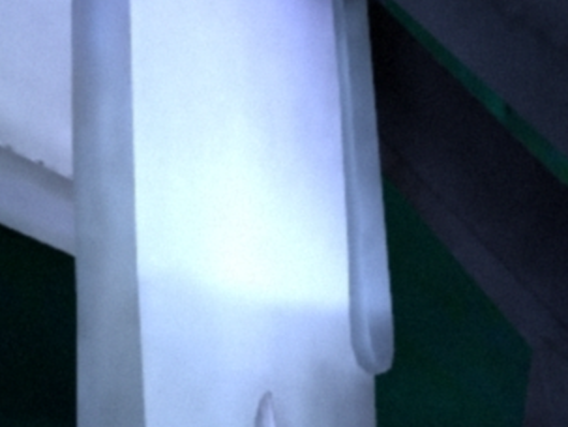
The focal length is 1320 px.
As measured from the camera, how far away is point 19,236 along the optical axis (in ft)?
0.87

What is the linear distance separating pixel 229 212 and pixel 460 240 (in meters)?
0.04

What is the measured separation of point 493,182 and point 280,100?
0.04m

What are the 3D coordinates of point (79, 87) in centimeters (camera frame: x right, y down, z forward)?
(-1.6, -1.0, 10.2)

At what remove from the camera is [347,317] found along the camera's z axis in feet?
0.33

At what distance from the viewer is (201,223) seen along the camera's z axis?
0.305 ft

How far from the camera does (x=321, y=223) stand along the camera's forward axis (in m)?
0.10

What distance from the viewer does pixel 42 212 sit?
0.828 feet

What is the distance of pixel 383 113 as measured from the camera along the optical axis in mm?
128

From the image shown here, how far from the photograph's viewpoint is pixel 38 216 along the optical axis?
25.4 centimetres

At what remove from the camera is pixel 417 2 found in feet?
0.31

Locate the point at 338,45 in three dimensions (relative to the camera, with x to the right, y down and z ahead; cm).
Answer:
(0.4, -1.4, 10.6)

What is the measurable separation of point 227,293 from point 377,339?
0.01 m

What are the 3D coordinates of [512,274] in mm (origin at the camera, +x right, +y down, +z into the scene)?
(21, 6, 125)

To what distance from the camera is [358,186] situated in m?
0.10

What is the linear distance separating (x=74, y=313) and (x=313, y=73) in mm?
179
